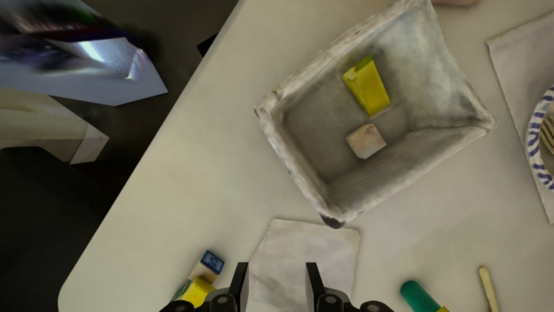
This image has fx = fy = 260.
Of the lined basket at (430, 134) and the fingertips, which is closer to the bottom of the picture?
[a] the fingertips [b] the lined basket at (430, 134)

a

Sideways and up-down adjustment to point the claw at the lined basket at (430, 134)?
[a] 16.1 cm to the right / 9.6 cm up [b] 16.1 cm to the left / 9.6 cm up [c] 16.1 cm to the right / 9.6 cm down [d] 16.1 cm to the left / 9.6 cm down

a

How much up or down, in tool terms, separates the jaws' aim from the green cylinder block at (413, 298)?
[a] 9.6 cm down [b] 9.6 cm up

a

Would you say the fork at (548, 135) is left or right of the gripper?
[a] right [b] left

a

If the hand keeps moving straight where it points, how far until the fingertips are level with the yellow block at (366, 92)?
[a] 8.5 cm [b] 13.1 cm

b

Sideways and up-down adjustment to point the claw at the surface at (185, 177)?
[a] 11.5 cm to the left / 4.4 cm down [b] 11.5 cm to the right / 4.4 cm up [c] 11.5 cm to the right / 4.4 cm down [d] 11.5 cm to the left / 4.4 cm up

d

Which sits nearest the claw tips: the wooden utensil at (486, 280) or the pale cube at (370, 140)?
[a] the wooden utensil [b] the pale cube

b

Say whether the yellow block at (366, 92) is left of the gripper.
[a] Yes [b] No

b

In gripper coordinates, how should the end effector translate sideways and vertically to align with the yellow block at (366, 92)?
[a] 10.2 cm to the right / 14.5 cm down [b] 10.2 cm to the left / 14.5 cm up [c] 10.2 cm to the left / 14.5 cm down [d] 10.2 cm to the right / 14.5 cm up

d

